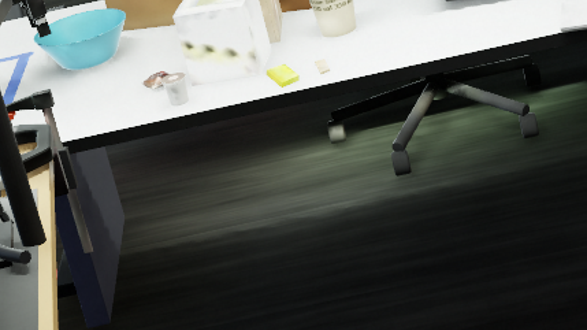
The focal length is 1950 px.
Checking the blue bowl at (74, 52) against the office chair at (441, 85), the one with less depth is the blue bowl.
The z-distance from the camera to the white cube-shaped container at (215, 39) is 3.3 m.
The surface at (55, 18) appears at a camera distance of 3.9 m.
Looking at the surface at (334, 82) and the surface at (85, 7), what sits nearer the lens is the surface at (334, 82).
